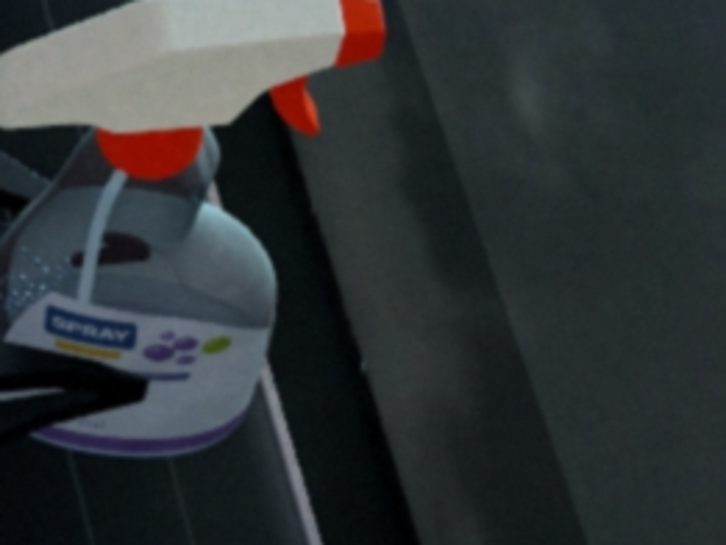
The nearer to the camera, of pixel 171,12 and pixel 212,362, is pixel 171,12.
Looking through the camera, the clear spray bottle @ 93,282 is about 97.9 centimeters away.
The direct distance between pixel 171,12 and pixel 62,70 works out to 3.5 centimeters.
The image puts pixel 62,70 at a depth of 88.9 centimeters.
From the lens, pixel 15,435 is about 103.0 centimeters away.
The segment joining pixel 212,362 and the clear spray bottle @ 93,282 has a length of 5.9 centimeters.
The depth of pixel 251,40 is 88.2 centimeters.
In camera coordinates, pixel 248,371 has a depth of 103.7 centimeters.
